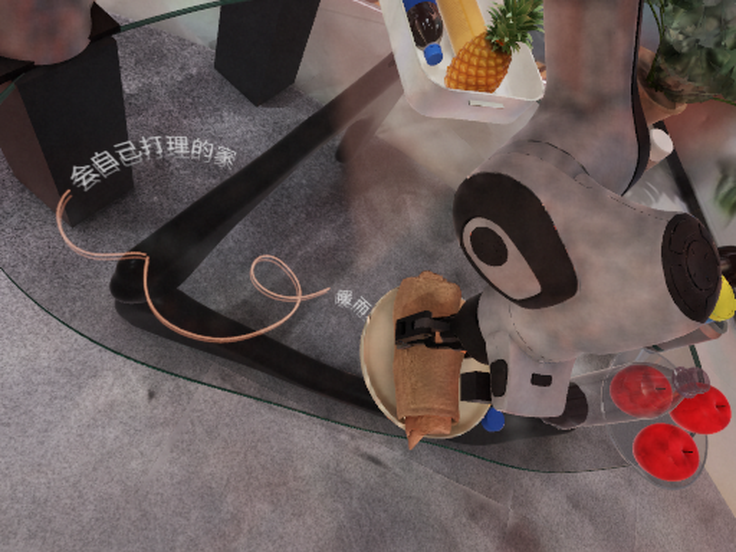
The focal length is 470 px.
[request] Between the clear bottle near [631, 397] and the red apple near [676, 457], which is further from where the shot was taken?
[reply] The red apple is further away.
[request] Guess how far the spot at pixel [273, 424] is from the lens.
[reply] Around 88.1 cm.
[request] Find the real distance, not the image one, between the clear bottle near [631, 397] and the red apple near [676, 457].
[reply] About 19.5 cm apart.
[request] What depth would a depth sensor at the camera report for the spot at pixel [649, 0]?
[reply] I'd say 130.8 cm.
